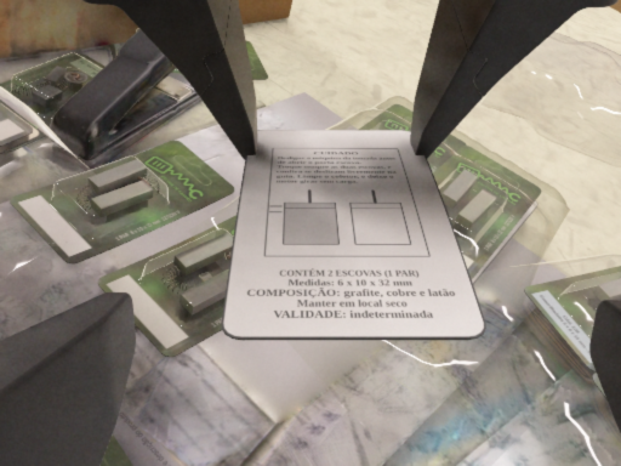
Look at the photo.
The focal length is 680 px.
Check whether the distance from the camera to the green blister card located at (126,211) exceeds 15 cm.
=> yes
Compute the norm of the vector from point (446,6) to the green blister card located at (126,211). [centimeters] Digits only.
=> 20.7
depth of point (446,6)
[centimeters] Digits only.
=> 18.4
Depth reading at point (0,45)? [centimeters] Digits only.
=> 42.1
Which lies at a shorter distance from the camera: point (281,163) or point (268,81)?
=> point (281,163)
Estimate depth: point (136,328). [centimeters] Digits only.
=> 29.8
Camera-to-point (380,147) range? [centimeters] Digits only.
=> 21.3
